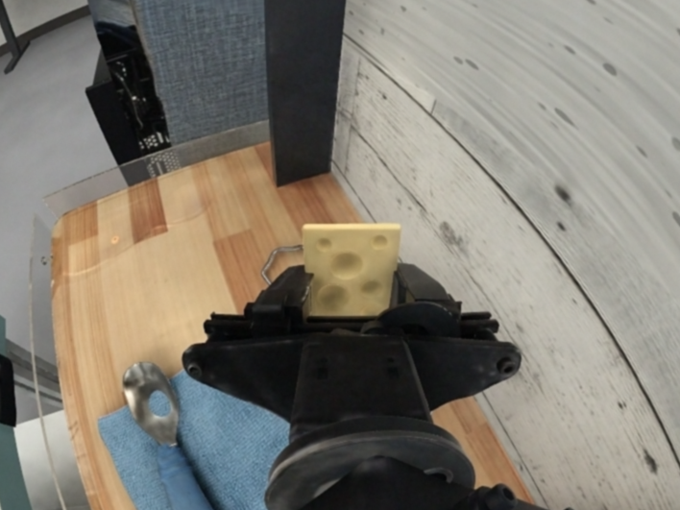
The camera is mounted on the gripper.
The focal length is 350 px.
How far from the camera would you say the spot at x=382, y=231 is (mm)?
Approx. 130 mm
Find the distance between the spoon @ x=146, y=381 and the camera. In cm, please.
Approx. 17.3 cm
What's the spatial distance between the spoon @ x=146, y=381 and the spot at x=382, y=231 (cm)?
Approx. 15.6 cm
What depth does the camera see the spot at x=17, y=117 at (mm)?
Approx. 1129 mm
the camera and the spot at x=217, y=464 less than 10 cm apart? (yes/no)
No
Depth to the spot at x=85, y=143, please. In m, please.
Approx. 1.022 m
